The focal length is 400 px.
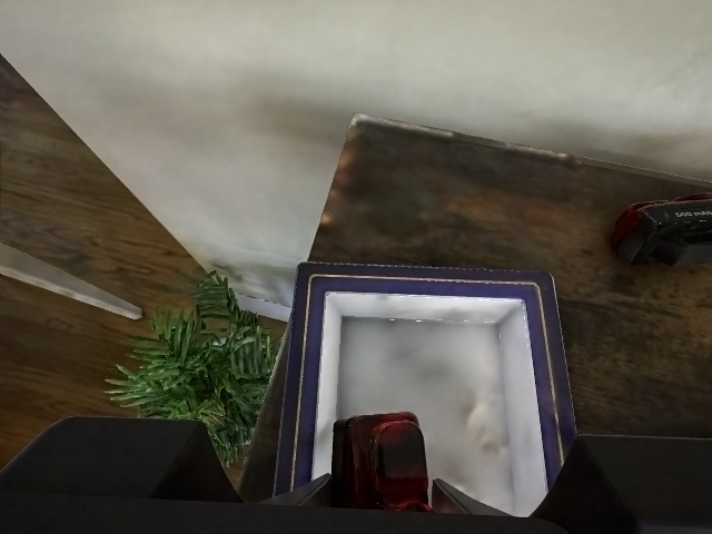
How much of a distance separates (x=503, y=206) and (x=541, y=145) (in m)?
0.06

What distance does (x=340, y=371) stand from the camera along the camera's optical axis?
0.22 m

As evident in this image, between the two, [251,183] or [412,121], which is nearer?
[412,121]

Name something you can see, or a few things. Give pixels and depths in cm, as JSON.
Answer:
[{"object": "potted plant", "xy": [234, 384], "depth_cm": 55.1}]

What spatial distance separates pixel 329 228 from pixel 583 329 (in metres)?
0.16

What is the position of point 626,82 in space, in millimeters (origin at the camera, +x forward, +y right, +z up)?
(222, 150, 102)

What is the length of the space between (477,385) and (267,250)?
444 millimetres

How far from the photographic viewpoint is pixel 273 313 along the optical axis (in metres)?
0.94

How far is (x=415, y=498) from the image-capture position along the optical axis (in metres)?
0.13

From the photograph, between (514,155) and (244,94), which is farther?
(244,94)

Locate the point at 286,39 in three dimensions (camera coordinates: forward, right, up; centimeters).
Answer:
(25.2, -4.4, 14.3)

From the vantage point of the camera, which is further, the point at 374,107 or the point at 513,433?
the point at 374,107

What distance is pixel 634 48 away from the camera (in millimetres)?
204

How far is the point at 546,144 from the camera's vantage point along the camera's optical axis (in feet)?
0.91

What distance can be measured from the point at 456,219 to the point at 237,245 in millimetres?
432

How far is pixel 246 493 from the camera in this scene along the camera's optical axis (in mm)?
202

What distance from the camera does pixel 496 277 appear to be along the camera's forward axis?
0.22 metres

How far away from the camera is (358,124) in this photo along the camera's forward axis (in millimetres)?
288
